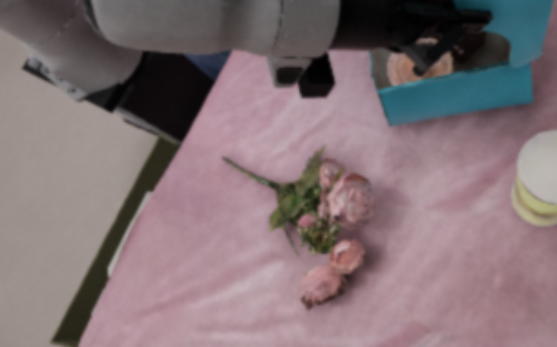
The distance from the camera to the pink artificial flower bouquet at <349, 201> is 64.1 centimeters.
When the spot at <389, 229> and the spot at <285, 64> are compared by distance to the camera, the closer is the spot at <285, 64>.
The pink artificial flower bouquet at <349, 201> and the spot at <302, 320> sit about 18.5 centimeters from each other.
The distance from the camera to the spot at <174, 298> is 80.3 centimeters.
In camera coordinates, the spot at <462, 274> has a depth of 65.6 centimeters.
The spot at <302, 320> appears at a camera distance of 71.7 centimeters.
